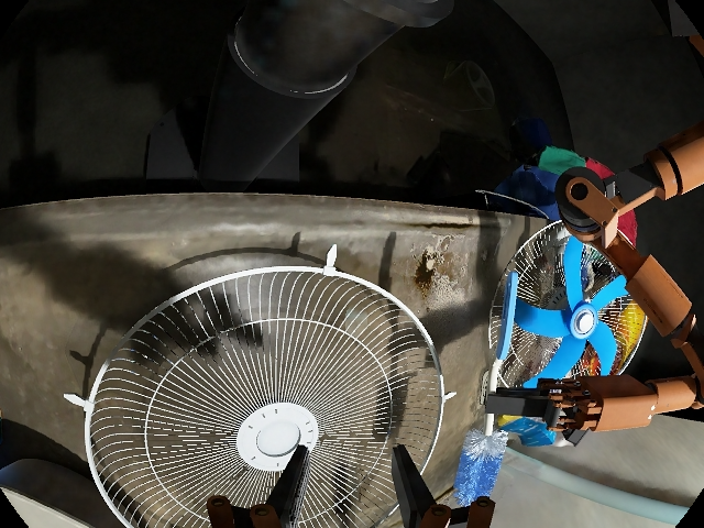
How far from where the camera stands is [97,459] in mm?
183

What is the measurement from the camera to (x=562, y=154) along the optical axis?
0.79 metres

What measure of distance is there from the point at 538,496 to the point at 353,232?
0.74 metres

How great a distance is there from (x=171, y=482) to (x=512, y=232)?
0.73 m

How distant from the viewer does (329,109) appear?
134.6cm

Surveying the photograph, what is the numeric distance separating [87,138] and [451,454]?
64.64 inches

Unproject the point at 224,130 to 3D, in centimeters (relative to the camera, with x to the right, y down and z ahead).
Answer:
(-17.8, -18.7, 34.6)

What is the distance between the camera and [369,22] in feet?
0.51

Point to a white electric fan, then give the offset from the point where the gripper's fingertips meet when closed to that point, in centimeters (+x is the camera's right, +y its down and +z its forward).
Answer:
(563, 300), offset (45.9, -4.1, 35.2)

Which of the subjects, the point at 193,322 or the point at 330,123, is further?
the point at 330,123

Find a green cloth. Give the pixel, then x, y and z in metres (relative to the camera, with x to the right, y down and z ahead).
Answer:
(561, 161), at (0.745, -0.366, 0.787)

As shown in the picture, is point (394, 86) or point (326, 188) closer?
point (326, 188)

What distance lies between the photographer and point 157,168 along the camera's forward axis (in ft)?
2.09

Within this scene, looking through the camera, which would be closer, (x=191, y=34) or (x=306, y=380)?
(x=306, y=380)

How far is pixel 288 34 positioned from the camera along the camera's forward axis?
0.567 feet

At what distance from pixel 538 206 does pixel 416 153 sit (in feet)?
3.08

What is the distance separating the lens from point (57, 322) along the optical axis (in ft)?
0.58

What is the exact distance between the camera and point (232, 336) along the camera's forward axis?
11.09 inches

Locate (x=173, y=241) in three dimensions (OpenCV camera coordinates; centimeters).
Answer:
(-17.3, -2.2, 24.0)
